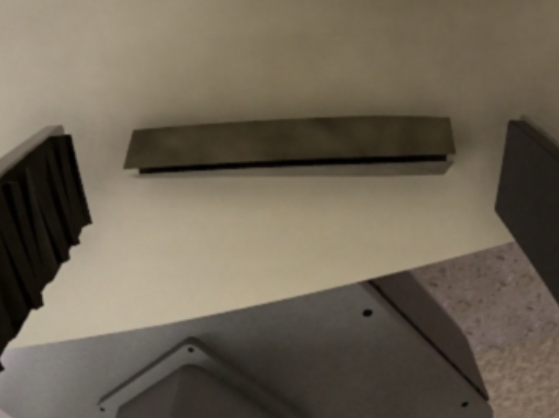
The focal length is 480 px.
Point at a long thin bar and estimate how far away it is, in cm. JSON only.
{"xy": [279, 143], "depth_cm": 9.0}
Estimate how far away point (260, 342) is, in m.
0.469
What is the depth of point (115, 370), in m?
0.493
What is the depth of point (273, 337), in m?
0.466
